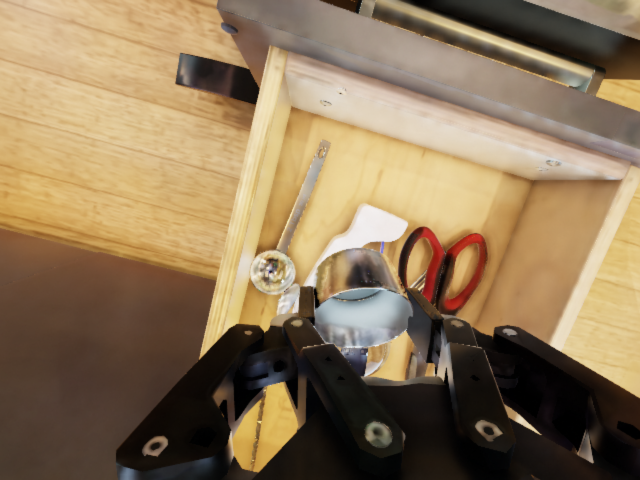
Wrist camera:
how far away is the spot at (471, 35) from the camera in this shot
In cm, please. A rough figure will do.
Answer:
It's roughly 19 cm from the lens.
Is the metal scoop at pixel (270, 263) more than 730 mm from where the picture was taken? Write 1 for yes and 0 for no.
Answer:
0
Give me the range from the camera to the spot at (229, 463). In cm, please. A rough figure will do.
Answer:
Looks like 7 cm.
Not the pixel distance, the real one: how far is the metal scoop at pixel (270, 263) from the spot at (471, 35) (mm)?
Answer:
The distance is about 236 mm.
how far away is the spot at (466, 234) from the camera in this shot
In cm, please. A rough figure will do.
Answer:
30 cm from the camera.
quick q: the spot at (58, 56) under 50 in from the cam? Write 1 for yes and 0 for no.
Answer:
1
